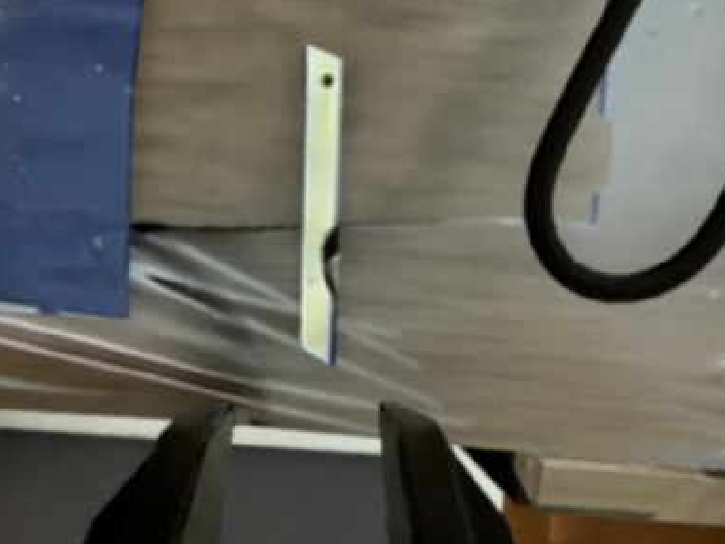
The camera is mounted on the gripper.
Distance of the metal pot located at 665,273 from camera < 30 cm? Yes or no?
yes
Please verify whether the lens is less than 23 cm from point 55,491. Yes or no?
no
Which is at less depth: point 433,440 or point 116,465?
point 433,440
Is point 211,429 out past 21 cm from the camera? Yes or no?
no
